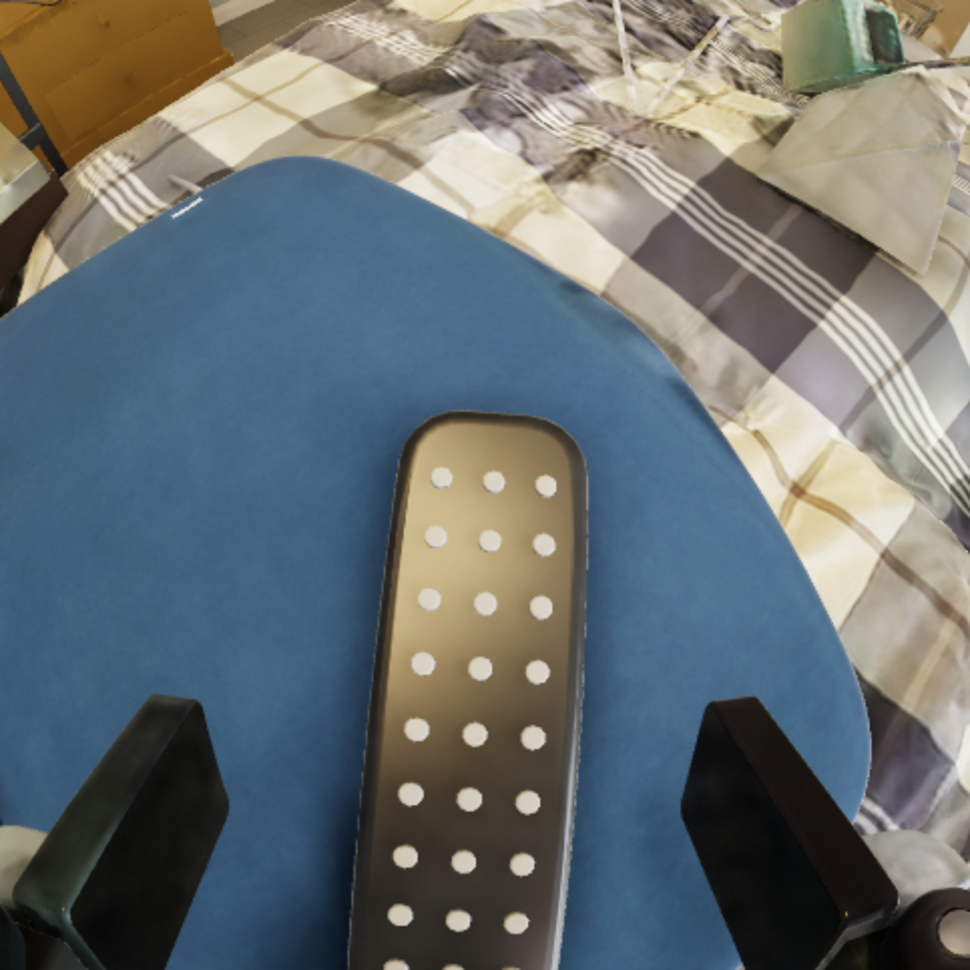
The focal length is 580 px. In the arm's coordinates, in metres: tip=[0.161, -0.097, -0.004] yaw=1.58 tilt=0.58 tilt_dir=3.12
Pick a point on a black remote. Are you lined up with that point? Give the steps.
Black remote: pixel (495, 661)
Where the gripper would land: (455, 720)
Error right in the picture ≈ 0.009 m
Error up in the picture ≈ 0.013 m
Picture right, in the arm's axes = (cos(yaw), sin(yaw)) = (cos(1.58), sin(1.58)) = (-0.009, 1.000)
Picture up, in the arm's axes = (-sin(yaw), cos(yaw)) = (-1.000, -0.009)
Move = error right × picture right + error up × picture up = 0.009 × (-0.009, 1.000) + 0.013 × (-1.000, -0.009) = (-0.013, 0.009) m
Target = tip + move = (0.161, -0.097) + (-0.013, 0.009) = (0.148, -0.088) m
Length of the move = √((-0.013)² + 0.009²) = 0.016 m
Lined up (within 0.02 m)? 0.016 < 0.02, so yes
